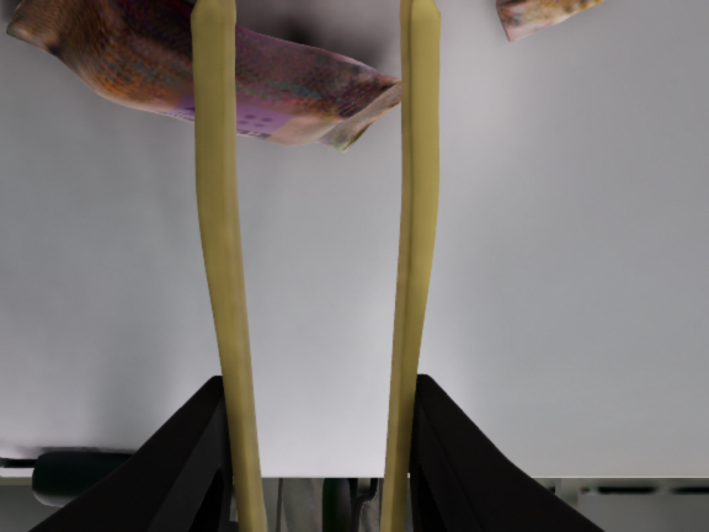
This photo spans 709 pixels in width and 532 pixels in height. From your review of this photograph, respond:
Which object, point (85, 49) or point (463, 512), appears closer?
point (463, 512)

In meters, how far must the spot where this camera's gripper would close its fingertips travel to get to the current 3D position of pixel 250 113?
0.070

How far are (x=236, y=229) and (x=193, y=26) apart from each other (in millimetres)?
32

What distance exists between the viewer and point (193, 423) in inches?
3.73

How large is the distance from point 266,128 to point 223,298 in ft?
0.241

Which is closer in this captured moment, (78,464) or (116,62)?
(116,62)

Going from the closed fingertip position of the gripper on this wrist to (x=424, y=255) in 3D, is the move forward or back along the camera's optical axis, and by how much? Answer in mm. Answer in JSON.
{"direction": "back", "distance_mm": 18}

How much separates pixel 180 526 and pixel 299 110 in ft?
0.327

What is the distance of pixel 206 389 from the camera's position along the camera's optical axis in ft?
0.352

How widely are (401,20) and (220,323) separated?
0.053m

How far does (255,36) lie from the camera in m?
0.152

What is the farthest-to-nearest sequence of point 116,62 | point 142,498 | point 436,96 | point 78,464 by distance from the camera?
1. point 78,464
2. point 116,62
3. point 436,96
4. point 142,498

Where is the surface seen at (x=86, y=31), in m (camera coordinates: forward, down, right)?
(0.142, -0.047, -0.054)

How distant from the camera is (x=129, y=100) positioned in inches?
5.78

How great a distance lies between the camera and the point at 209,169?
0.099 meters

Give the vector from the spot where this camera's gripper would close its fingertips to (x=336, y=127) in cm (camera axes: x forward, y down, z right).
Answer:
(6.7, -6.0, 0.1)

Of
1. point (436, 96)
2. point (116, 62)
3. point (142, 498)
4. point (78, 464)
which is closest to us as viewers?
point (142, 498)

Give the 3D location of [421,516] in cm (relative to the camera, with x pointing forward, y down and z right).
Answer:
(10.5, 3.7, 1.0)

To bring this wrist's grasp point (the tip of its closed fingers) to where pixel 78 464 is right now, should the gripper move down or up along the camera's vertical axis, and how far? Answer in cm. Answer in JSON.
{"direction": "down", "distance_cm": 12.1}

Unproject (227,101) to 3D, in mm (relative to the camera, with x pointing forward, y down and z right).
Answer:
(102, -24, -18)

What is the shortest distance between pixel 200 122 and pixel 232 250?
0.020 metres

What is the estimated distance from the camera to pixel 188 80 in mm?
145

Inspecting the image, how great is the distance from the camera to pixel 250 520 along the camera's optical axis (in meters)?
0.110

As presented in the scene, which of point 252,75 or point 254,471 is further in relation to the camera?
point 252,75

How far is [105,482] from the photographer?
3.07 inches

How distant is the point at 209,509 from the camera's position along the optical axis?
4.13 inches

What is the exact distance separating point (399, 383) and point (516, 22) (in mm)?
94
